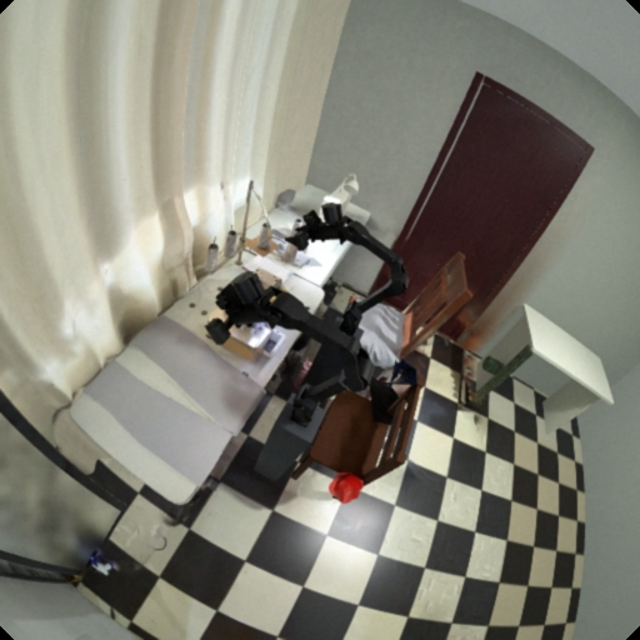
Check whether the distance from the camera to the metal thread stand near (223, 258) is below 83 centimeters. Write 1 for yes and 0 for no.
0

what depth is the wooden chair near (454, 275) at
Somewhere near 144.7 centimeters.

What's the depth of point (345, 205) in this frame?
Roughly 196.1 centimeters from the viewpoint.

What's the z-distance of point (198, 480) from the camera?
Estimated at 75.9 centimeters.

What distance is point (213, 394) from the camera at?
It's about 96.6 centimeters away.

Calculate the distance from point (345, 205) to the wooden chair near (454, 275).
It's about 91.0 centimeters.

Ranking point (404, 281) and point (319, 376) by distance from the camera, which comes out farther?
Point (319, 376), by depth.

